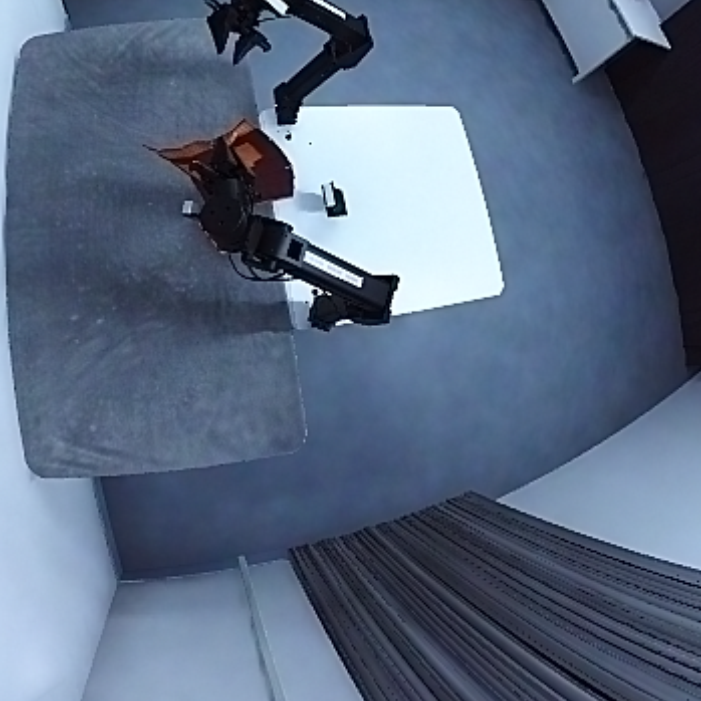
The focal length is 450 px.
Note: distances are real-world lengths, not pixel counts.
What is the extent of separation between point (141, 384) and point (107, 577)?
1.037m

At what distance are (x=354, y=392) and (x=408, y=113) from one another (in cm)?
122.4

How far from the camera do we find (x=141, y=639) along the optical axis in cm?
121.3

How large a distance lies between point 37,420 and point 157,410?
336 mm

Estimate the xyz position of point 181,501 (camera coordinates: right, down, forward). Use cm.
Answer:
(-69.6, 69.1, 179.5)

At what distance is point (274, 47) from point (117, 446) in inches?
82.17

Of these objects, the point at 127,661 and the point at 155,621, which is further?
the point at 155,621

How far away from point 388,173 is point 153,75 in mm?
795

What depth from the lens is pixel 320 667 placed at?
110.3 cm

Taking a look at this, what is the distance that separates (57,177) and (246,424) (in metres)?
0.864

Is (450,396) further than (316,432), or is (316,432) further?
(450,396)

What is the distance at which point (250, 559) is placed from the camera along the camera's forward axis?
1845 millimetres

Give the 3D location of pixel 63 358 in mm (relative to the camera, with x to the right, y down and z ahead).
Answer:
(-730, 53, 986)

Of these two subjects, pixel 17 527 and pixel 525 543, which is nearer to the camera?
pixel 17 527

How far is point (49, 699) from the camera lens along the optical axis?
68.5 cm

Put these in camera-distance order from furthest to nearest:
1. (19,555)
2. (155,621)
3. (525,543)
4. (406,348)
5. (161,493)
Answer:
1. (406,348)
2. (161,493)
3. (525,543)
4. (155,621)
5. (19,555)

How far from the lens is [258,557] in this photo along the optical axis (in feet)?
6.110

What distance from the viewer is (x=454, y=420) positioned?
88.09 inches

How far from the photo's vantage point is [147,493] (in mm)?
1745

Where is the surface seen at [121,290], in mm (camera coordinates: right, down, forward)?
(-590, -140, 1038)

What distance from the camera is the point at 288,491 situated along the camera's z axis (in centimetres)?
195.3

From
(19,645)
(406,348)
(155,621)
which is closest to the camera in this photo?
(19,645)

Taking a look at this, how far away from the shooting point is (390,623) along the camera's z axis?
1.271 m
